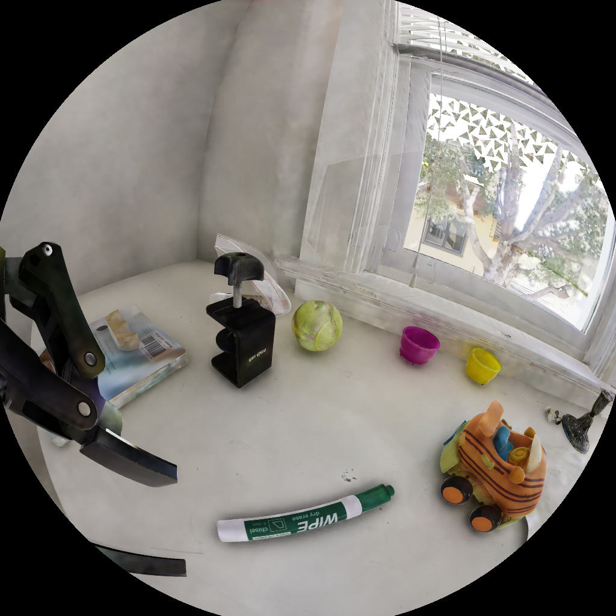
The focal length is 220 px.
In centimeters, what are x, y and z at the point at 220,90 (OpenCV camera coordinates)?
(-22.4, -55.7, 33.4)

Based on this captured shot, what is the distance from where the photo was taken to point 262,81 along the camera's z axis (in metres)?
0.289

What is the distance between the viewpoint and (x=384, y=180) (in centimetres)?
31.3

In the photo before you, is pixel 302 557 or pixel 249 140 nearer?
pixel 302 557

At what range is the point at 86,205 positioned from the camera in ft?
0.753

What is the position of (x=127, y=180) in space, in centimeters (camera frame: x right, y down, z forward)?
(-36.9, -26.1, 28.8)

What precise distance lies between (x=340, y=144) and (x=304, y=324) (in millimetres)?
280

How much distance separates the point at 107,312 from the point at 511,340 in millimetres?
631

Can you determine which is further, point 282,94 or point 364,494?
point 282,94

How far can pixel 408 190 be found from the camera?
0.304 metres

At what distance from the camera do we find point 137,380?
0.513 feet

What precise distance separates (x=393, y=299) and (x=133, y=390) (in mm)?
330

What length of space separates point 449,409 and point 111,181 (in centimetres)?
66.6

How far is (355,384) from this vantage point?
9.10 inches

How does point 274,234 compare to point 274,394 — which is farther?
point 274,234

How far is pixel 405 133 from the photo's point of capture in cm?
26.3

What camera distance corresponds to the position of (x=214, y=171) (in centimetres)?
42.4
